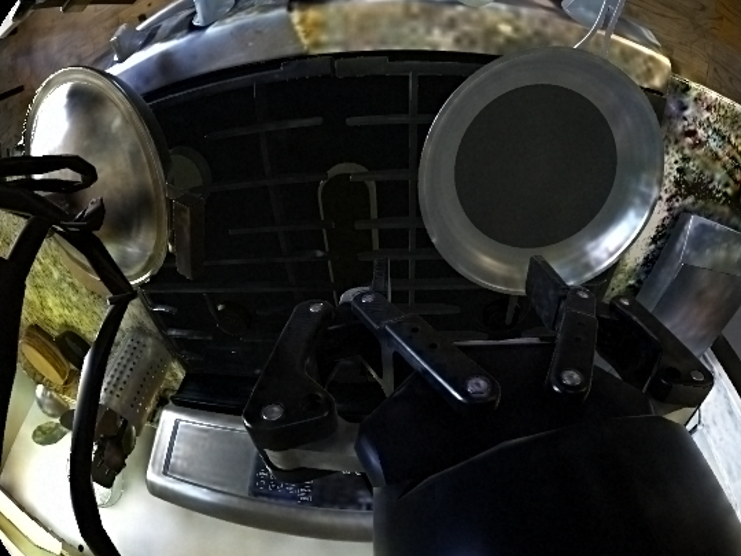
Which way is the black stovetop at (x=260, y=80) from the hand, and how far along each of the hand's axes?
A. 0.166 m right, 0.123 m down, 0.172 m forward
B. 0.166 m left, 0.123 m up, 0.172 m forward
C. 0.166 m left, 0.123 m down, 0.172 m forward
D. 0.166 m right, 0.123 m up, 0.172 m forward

B

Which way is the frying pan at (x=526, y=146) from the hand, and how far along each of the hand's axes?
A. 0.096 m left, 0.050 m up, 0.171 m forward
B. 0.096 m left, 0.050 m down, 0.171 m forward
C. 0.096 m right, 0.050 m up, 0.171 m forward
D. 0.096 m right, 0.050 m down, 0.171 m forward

C

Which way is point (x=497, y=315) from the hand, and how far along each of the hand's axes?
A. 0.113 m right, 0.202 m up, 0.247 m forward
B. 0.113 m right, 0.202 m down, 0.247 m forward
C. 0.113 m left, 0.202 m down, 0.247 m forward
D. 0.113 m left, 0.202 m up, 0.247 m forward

B

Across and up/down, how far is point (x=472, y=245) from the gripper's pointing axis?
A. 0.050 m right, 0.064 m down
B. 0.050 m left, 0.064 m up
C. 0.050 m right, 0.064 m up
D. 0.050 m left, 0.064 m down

A

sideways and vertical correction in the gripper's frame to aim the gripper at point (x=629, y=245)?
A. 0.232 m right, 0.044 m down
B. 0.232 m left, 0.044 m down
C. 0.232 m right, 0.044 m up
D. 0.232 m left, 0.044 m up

A

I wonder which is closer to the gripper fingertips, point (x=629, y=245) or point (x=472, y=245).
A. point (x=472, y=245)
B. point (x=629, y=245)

A

